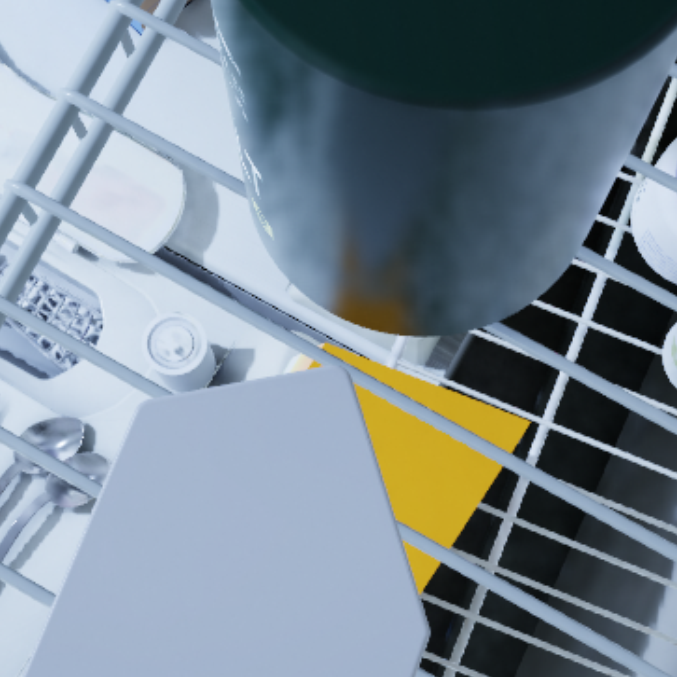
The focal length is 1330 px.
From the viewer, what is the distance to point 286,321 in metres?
1.046

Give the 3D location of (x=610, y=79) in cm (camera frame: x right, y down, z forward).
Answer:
(3.8, -3.6, 18.6)

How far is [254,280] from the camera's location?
101.4cm

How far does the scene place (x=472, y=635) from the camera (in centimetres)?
181.5

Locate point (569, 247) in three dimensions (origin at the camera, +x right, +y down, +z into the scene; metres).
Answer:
(0.047, -0.018, 0.270)

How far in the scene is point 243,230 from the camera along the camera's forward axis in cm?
102.1

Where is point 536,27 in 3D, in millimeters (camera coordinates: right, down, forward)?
(27, -43, 186)

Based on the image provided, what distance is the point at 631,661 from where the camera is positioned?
275 millimetres

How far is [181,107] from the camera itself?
1.040m

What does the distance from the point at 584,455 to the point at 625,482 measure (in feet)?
0.813

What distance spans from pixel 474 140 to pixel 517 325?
1801 mm

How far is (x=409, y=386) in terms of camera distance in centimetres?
54.4

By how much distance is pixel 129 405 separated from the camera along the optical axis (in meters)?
0.987

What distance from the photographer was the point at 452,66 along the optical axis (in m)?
0.185

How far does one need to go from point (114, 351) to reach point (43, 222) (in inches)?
26.64
